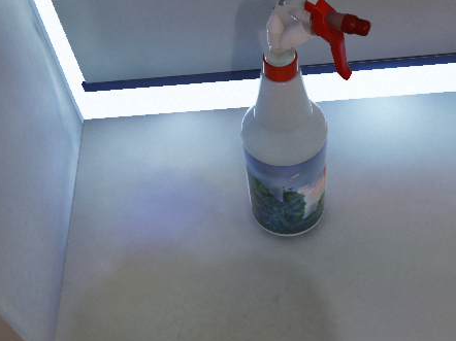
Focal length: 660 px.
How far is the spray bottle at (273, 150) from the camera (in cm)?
66.0
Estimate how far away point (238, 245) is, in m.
0.769
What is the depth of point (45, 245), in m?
0.728
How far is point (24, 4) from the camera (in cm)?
70.8
